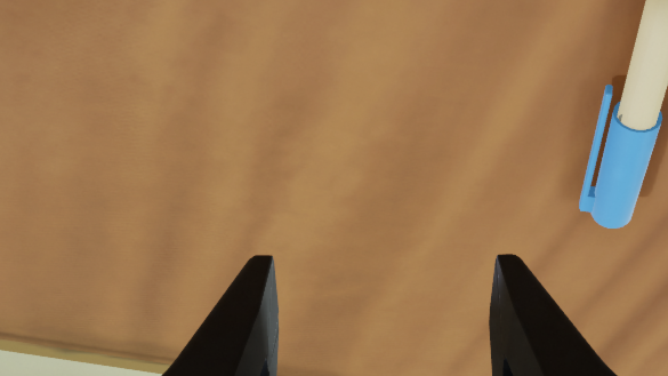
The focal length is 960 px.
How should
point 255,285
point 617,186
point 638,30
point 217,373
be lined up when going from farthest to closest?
point 617,186 > point 638,30 > point 255,285 > point 217,373

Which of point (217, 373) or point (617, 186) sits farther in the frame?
point (617, 186)

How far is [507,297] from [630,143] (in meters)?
0.108

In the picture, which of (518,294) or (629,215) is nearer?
(518,294)

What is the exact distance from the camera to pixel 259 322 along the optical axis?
12.0cm

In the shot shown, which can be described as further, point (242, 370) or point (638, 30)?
point (638, 30)

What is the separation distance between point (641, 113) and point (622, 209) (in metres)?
0.033

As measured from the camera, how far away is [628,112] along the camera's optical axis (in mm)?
214

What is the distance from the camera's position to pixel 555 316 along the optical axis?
4.53 inches

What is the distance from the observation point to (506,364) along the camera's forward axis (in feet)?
0.421

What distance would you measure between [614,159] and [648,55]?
0.107 feet

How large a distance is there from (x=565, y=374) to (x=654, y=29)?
114 mm

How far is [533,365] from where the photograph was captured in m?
0.107

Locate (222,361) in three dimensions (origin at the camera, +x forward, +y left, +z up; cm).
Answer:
(10.6, 1.2, -1.9)

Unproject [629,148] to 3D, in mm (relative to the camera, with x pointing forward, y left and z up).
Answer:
(219, -68, 9)

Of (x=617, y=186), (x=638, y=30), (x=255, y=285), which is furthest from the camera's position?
(x=617, y=186)

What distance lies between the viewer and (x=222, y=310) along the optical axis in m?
0.118

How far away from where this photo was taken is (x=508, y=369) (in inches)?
5.07

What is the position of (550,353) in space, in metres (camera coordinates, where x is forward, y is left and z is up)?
(0.106, -0.024, -0.019)

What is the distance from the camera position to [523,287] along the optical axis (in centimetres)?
12.3

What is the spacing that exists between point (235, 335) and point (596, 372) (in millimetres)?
41

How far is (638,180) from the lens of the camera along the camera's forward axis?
229 millimetres
